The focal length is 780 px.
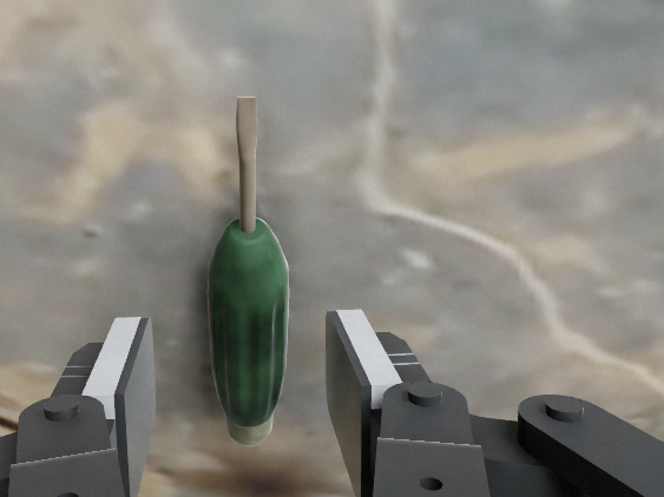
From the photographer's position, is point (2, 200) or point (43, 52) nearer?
point (43, 52)

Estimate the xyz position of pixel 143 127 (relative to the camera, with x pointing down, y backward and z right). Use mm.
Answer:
(-21, -133, -33)

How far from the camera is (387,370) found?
5.08 inches

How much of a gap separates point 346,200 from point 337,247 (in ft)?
0.043

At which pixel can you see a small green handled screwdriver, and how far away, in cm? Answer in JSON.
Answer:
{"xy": [238, 259], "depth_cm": 14.0}

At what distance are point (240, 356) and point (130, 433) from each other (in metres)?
0.035

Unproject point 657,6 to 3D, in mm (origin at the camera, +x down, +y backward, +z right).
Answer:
(-39, -127, 52)

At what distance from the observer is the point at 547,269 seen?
17.1cm

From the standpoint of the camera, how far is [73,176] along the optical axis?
140mm

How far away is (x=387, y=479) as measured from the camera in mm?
88

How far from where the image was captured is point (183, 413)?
19.8 centimetres

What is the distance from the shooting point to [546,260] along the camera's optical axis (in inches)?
6.65

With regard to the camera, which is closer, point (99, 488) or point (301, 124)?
point (99, 488)

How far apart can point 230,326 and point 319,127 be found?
1.67 inches

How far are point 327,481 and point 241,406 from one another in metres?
0.069

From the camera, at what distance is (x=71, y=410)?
0.357 ft

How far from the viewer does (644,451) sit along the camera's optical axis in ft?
0.344
